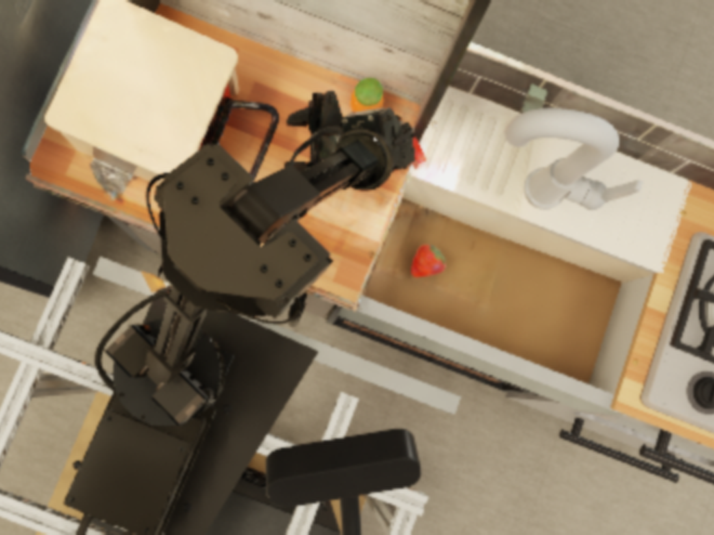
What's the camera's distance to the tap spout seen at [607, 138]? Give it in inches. 28.1 inches
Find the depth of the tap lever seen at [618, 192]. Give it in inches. 33.1 inches
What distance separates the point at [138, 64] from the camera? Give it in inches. 31.6 inches
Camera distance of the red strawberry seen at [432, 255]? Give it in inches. 38.3 inches
